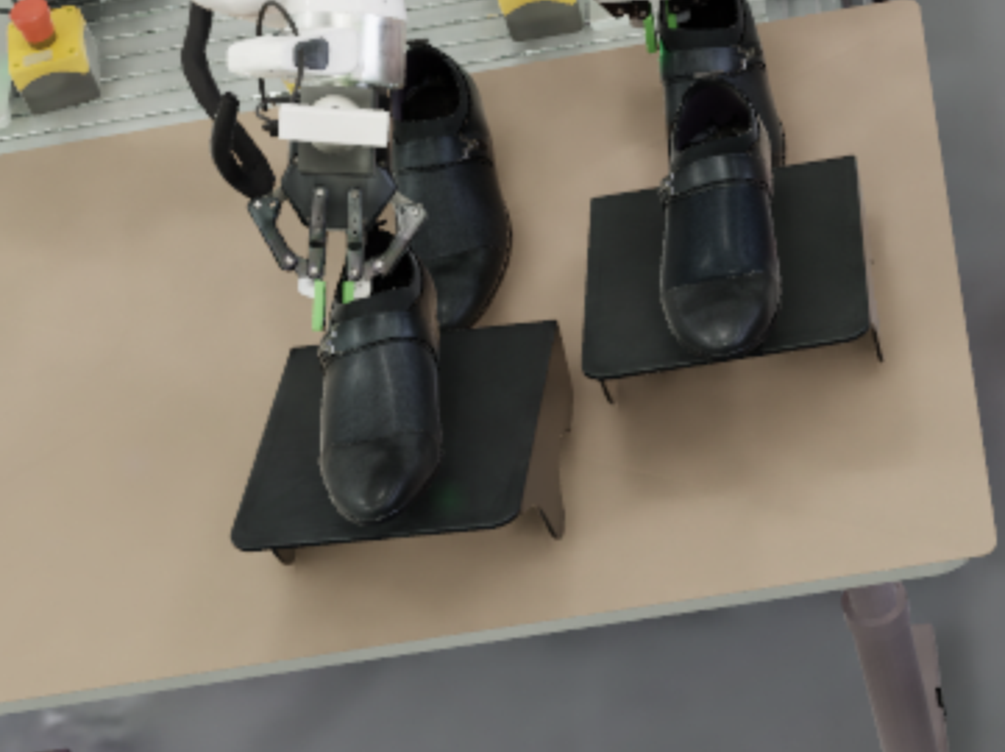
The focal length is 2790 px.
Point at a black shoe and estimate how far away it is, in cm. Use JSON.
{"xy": [368, 341], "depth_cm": 200.0}
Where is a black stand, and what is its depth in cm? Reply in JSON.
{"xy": [833, 293], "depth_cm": 205.2}
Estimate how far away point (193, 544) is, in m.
2.16
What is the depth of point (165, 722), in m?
3.18
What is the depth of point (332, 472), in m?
1.97
